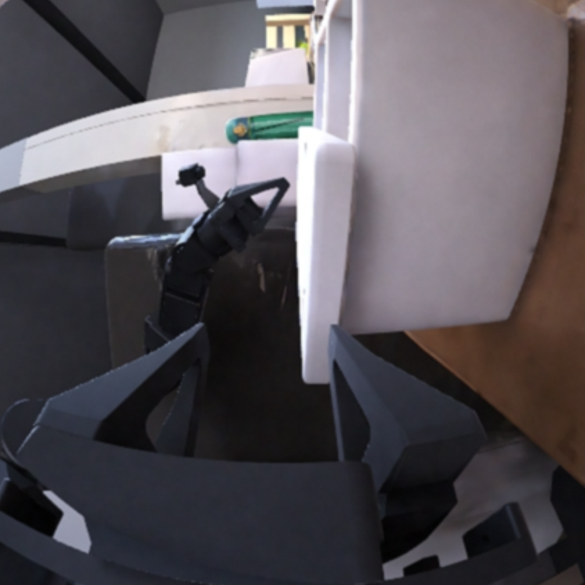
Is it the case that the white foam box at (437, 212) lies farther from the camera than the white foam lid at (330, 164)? yes
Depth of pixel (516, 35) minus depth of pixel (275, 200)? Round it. approximately -30 cm
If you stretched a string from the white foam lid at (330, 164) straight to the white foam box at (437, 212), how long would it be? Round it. approximately 8 cm
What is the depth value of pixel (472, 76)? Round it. approximately 12 cm
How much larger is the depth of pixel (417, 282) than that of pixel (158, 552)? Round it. approximately 16 cm
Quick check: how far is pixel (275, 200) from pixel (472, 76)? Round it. approximately 31 cm
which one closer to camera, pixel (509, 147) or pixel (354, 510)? pixel (354, 510)
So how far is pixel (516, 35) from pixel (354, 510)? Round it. approximately 23 cm
